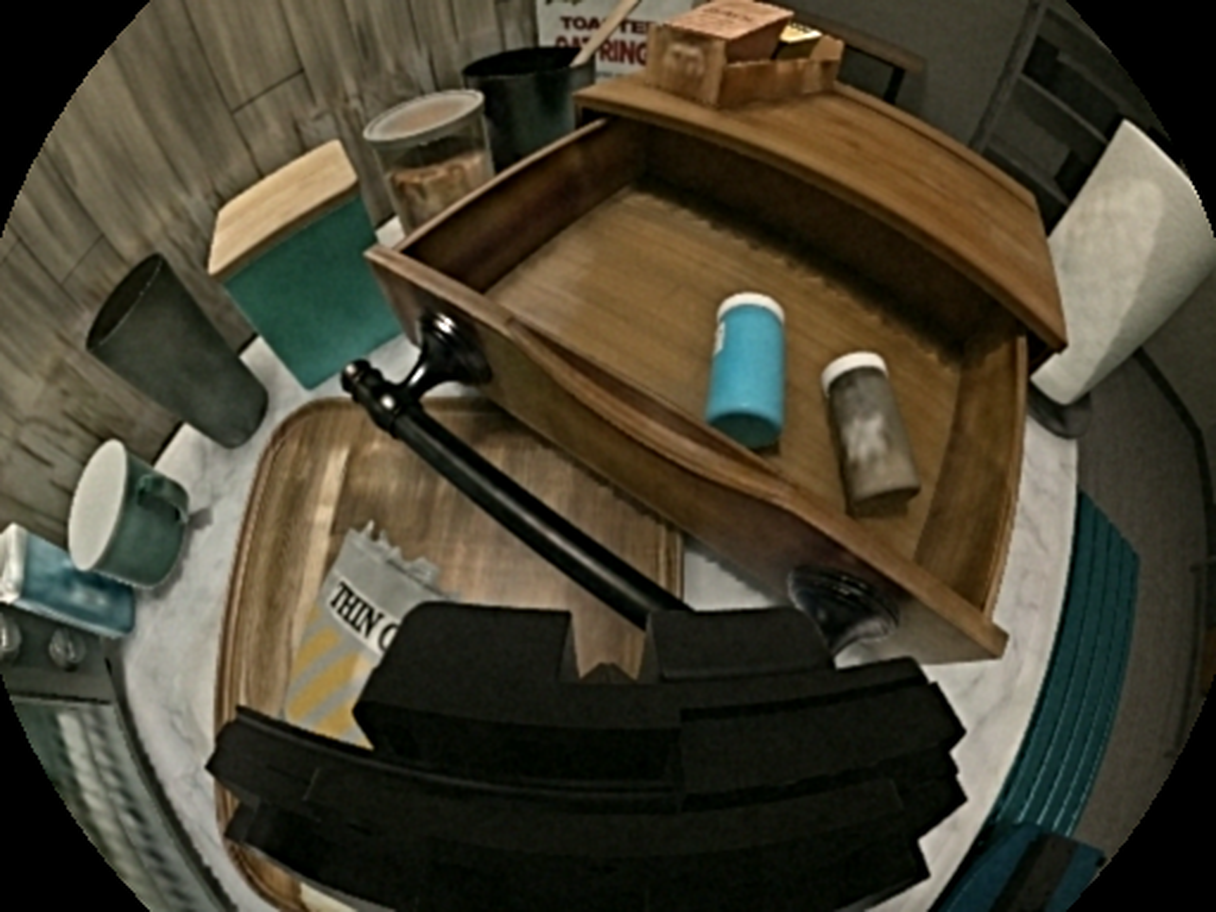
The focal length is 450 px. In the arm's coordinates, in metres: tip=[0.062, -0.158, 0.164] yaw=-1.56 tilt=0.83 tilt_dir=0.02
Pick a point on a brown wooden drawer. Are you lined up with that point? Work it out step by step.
Brown wooden drawer: at (571, 264)
Where the gripper would land if it went straight down: (607, 664)
Offset right in the image: about -0.030 m
Offset up in the image: about 0.267 m
Image right, in the arm's axes = (cos(yaw), sin(yaw)) = (cos(-1.56), sin(-1.56)) = (0.011, -1.000)
Image up, in the arm's axes = (-sin(yaw), cos(yaw)) = (1.000, 0.011)
Move = offset right * image right + offset up * image up = -0.030 * (0.011, -1.000) + 0.267 * (1.000, 0.011) = (0.267, 0.033) m
New position = tip + move = (0.062, -0.158) + (0.267, 0.033) = (0.329, -0.125) m
Length of the move = sqrt(0.267^2 + 0.033^2) = 0.269 m
Lined up (within 0.02 m)? 0.269 >= 0.02, so no
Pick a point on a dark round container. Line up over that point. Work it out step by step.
Dark round container: at (198, 378)
Where the gripper would land if it went straight down: (607, 664)
Offset right in the image: about -0.298 m
Offset up in the image: about 0.148 m
Image right, in the arm's axes = (cos(yaw), sin(yaw)) = (cos(-1.56), sin(-1.56)) = (0.011, -1.000)
Image up, in the arm's axes = (-sin(yaw), cos(yaw)) = (1.000, 0.011)
Move = offset right * image right + offset up * image up = -0.298 * (0.011, -1.000) + 0.148 * (1.000, 0.011) = (0.145, 0.300) m
New position = tip + move = (0.062, -0.158) + (0.145, 0.300) = (0.207, 0.142) m
Length of the move = sqrt(0.145^2 + 0.300^2) = 0.333 m
Lined up before moving (within 0.02 m)? 0.333 >= 0.02, so no
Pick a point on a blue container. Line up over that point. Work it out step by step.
Blue container: at (749, 385)
Where the gripper would land if it went straight down: (607, 664)
Offset right in the image: about 0.069 m
Offset up in the image: about 0.130 m
Image right, in the arm's axes = (cos(yaw), sin(yaw)) = (cos(-1.56), sin(-1.56)) = (0.011, -1.000)
Image up, in the arm's axes = (-sin(yaw), cos(yaw)) = (1.000, 0.011)
Move = offset right * image right + offset up * image up = 0.069 * (0.011, -1.000) + 0.130 * (1.000, 0.011) = (0.131, -0.068) m
New position = tip + move = (0.062, -0.158) + (0.131, -0.068) = (0.193, -0.226) m
Length of the move = sqrt(0.131^2 + (-0.068)^2) = 0.148 m
Lined up before moving (within 0.02 m)? 0.148 >= 0.02, so no
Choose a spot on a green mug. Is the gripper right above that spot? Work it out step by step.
Green mug: at (146, 528)
Where the gripper would land if it went straight down: (607, 664)
Offset right in the image: about -0.361 m
Offset up in the image: about 0.040 m
Image right, in the arm's axes = (cos(yaw), sin(yaw)) = (cos(-1.56), sin(-1.56)) = (0.011, -1.000)
Image up, in the arm's axes = (-sin(yaw), cos(yaw)) = (1.000, 0.011)
Move = offset right * image right + offset up * image up = -0.361 * (0.011, -1.000) + 0.040 * (1.000, 0.011) = (0.036, 0.361) m
New position = tip + move = (0.062, -0.158) + (0.036, 0.361) = (0.098, 0.203) m
Length of the move = sqrt(0.036^2 + 0.361^2) = 0.363 m
Lined up (within 0.02 m)? 0.363 >= 0.02, so no
